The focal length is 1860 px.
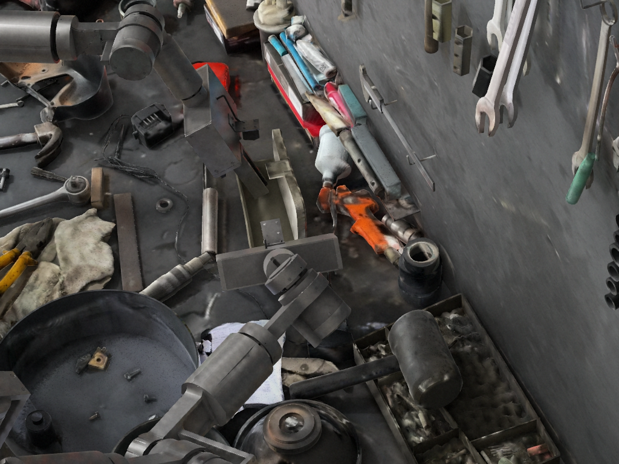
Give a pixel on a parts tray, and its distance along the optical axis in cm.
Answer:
(444, 306), 256.3 cm

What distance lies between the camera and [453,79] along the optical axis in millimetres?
2298

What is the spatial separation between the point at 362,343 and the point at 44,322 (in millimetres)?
440

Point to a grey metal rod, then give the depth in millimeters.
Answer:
[209,231], 2697 millimeters

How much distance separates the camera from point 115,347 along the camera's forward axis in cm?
259.4

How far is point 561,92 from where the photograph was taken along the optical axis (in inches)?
78.69

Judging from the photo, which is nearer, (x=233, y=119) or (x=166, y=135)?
(x=233, y=119)

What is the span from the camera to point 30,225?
107.66 inches

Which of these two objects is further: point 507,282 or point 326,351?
point 326,351

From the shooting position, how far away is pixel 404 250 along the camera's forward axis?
2575 mm

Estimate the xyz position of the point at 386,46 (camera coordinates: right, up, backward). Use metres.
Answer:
(0.103, 0.249, -2.503)

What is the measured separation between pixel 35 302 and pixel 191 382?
0.468m

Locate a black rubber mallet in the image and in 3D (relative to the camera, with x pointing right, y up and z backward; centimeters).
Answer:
(419, 358), at (14.2, -16.4, -241.3)

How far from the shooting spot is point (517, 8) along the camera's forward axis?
1.882 m

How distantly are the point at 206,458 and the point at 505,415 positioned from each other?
1.632ft

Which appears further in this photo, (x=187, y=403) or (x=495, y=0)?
(x=187, y=403)

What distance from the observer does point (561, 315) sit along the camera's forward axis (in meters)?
2.243

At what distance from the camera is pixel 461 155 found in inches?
93.38

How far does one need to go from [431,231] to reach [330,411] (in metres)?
0.307

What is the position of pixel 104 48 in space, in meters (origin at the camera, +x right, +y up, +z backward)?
(-0.277, 0.248, -2.525)
